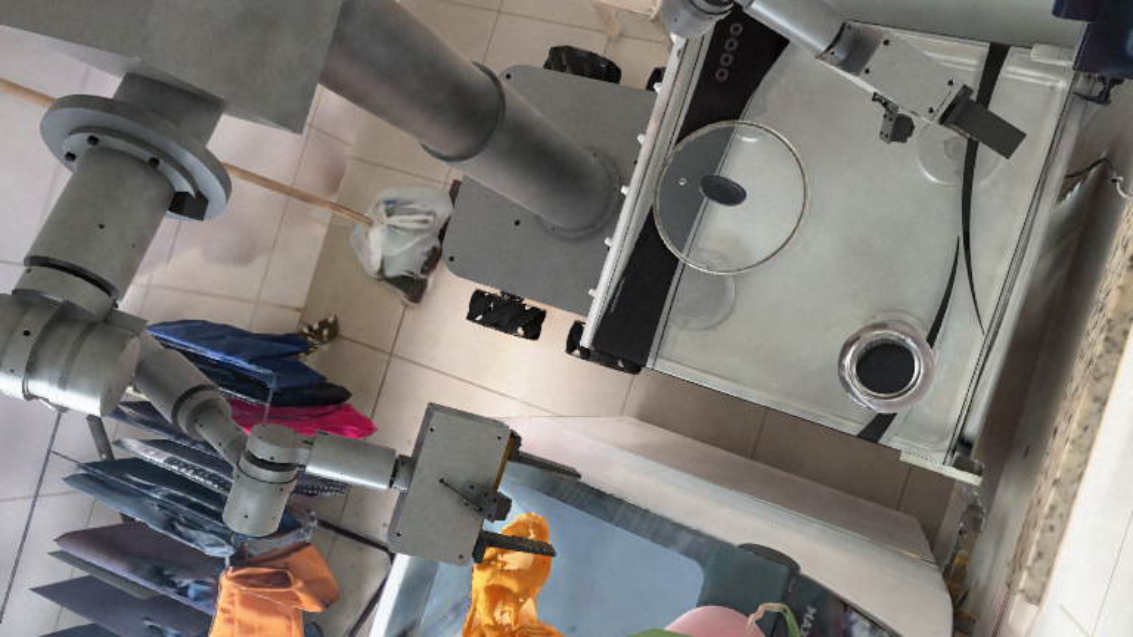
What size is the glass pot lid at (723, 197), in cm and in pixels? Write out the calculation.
True size ≈ 20.0 cm
Endpoints: (653, 197), (808, 197)
Apparent size = 808 - 653 = 155 px
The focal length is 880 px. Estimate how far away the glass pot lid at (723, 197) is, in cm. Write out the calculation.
Depth = focal length · true size / apparent size = 880 · 20.0 / 155 = 113.5 cm
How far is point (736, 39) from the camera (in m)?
1.166
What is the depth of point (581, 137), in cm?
185.5
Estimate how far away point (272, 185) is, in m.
1.875
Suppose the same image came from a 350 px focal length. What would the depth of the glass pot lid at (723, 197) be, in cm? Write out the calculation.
Depth = focal length · true size / apparent size = 350 · 20.0 / 155 = 45.2 cm
